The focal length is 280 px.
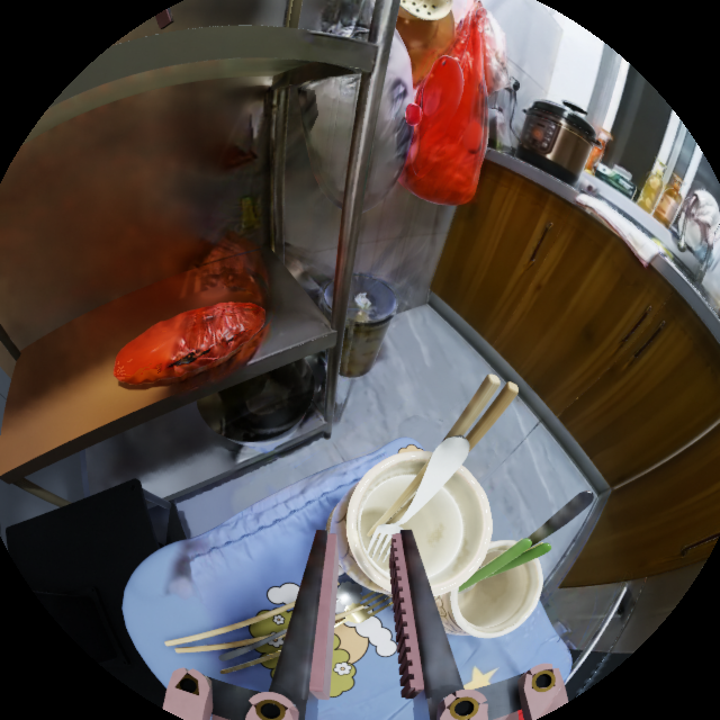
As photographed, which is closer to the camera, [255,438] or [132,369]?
[132,369]

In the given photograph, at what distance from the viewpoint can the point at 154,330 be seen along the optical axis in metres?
0.375

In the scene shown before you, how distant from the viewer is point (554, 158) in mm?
595

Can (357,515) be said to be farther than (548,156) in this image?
No

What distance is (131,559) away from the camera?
0.294m

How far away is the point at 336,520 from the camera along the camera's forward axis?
0.526 feet

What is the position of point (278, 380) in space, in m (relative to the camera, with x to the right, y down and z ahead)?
(-0.207, 0.053, 0.681)

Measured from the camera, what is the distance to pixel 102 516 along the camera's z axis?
0.324 m

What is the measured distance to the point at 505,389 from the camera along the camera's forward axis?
0.110 meters

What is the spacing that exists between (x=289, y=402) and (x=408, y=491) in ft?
1.760

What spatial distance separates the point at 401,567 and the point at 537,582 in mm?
174

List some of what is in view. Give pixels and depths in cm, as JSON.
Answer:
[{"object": "green tulip spoon", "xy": [506, 558], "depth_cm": 13.9}, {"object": "pressure cooker", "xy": [541, 133], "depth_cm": 56.7}, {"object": "wooden chopstick", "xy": [272, 613], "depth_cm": 18.0}, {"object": "silver fork", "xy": [430, 486], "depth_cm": 14.9}]

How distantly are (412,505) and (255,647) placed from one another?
0.226 m

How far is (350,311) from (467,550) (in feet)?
3.019

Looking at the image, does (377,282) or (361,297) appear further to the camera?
(361,297)

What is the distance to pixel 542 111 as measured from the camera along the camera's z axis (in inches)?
20.09

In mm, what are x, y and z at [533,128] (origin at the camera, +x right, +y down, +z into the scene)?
(606, -806, 583)

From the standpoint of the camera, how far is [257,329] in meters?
0.437
